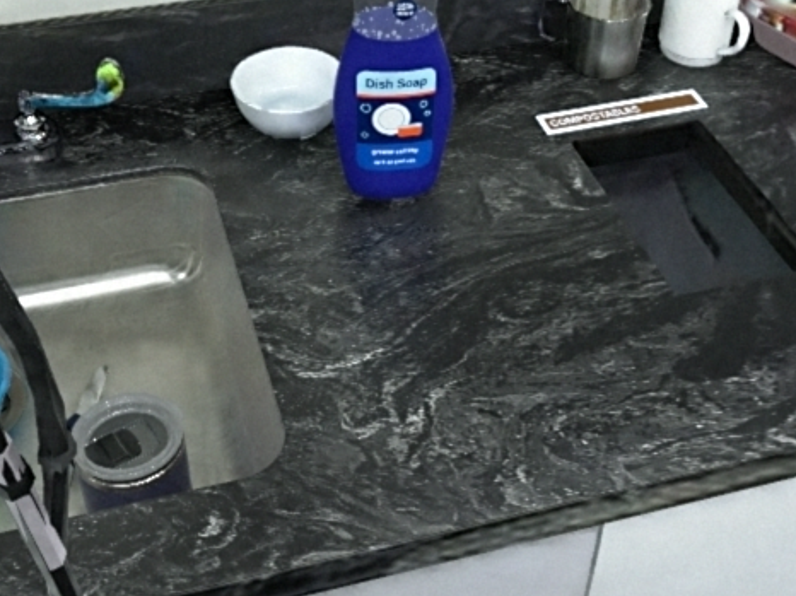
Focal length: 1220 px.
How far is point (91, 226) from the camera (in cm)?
122.2
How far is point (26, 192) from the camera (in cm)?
117.2
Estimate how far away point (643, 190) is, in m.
1.49
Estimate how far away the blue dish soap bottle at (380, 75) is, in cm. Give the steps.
Physical span ≈ 10.6 cm
Edge pixels: (334, 75), (452, 75)
Span in the image = 452 - 334 = 118 px
Depth = focal length × physical span / span in the image = 1220 × 10.6 / 118 = 109.6 cm
